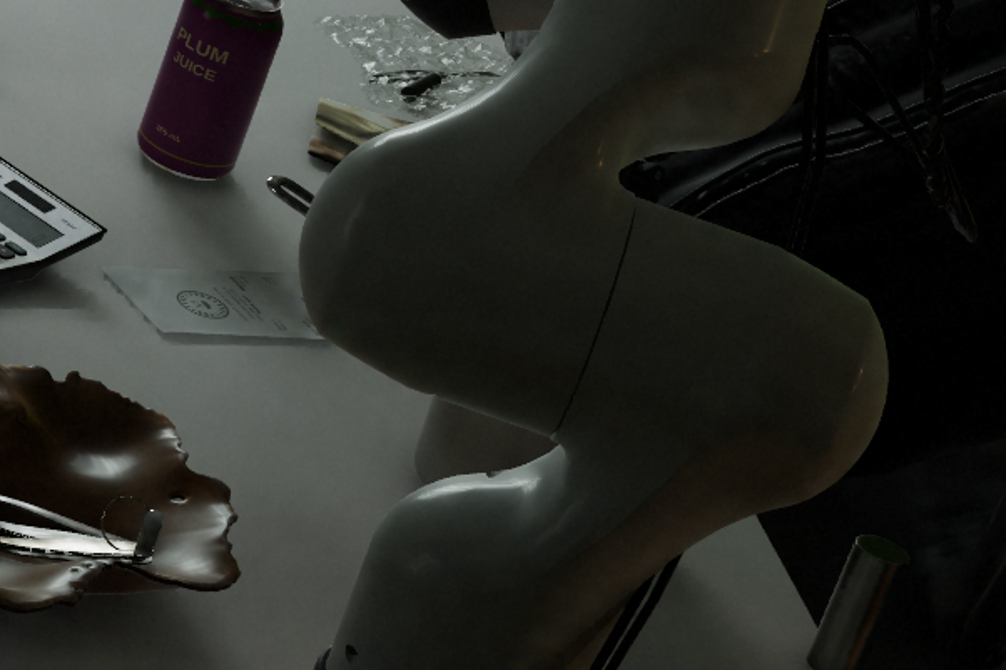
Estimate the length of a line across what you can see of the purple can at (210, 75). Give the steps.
True size ≈ 6.5 cm
Edges: (163, 59), (260, 93)
Size in the image = sqrt((260 - 163)^2 + (93 - 59)^2) = 103 px
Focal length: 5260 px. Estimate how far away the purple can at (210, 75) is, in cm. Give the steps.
Distance from the camera = focal length * true size / size in the image = 5260 * 6.5 / 103 = 331.9 cm
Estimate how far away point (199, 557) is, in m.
2.765
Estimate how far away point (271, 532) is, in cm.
291.7
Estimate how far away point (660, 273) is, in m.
2.193
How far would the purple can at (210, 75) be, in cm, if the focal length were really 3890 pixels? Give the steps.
Distance from the camera = focal length * true size / size in the image = 3890 * 6.5 / 103 = 245.5 cm
